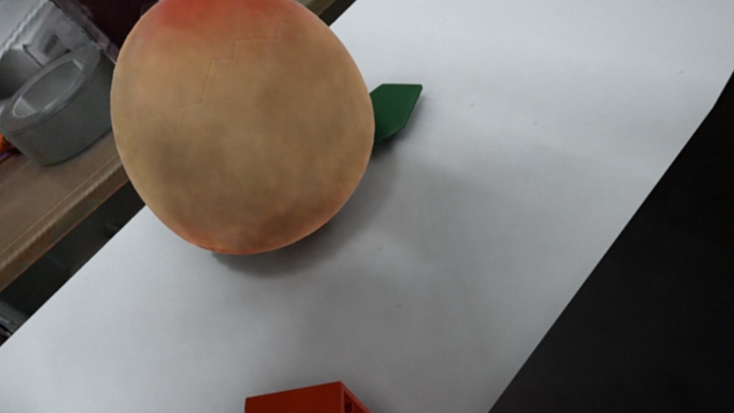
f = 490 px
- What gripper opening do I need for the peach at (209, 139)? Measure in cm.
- Close to 6.7 centimetres.
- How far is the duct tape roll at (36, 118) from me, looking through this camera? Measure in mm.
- I'd say 411 millimetres.
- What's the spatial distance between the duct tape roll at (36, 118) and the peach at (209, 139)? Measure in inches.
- roughly 14.5 inches
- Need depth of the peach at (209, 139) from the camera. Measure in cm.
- Close to 11.1 centimetres.
